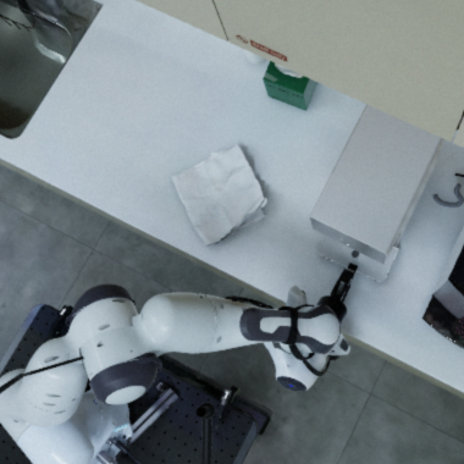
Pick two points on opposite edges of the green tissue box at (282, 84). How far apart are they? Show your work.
Actual span ≈ 16.9 cm
Endpoints: (254, 71), (311, 97)
Apparent span = √((311 − 254)² + (97 − 71)²) = 63 px
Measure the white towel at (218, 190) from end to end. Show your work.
Actual span ≈ 20.7 cm
Endpoints: (204, 161), (238, 230)
Apparent span = √((238 − 204)² + (230 − 161)²) = 77 px
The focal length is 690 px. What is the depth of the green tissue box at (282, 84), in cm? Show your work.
Distance = focal length × actual span ÷ apparent span = 690 × 16.9 ÷ 63 = 185.1 cm
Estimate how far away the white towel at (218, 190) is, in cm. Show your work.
Distance = focal length × actual span ÷ apparent span = 690 × 20.7 ÷ 77 = 185.5 cm
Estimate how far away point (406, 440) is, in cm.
243.8
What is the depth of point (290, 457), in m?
2.440
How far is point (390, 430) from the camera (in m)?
2.449
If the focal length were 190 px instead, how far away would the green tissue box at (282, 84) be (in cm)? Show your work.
Distance = focal length × actual span ÷ apparent span = 190 × 16.9 ÷ 63 = 51.0 cm
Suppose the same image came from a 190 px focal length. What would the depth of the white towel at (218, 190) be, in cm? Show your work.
Distance = focal length × actual span ÷ apparent span = 190 × 20.7 ÷ 77 = 51.1 cm
